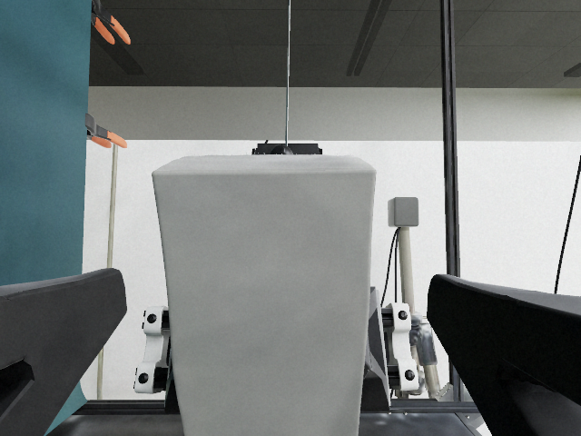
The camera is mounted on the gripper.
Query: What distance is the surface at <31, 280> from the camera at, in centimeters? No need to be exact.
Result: 57cm
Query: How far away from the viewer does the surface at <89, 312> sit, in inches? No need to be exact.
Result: 3in
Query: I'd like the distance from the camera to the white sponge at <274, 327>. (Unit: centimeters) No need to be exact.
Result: 11cm
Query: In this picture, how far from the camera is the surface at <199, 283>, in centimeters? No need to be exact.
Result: 10cm
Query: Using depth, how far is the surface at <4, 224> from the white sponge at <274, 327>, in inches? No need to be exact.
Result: 22in
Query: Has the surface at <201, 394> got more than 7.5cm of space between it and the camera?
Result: yep
